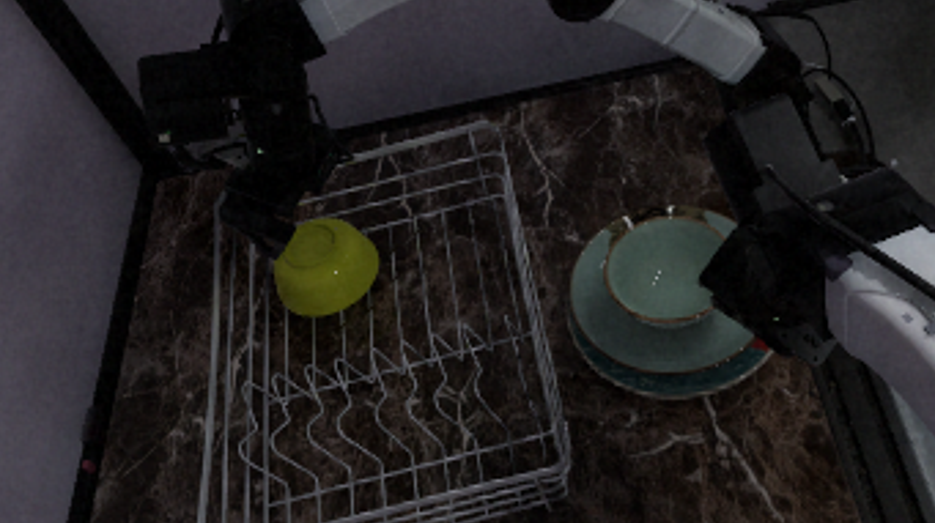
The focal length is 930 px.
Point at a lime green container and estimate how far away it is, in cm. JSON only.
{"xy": [302, 275], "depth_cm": 94.1}
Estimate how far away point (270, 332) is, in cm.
99.6
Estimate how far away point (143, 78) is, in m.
0.712
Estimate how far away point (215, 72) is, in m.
0.723
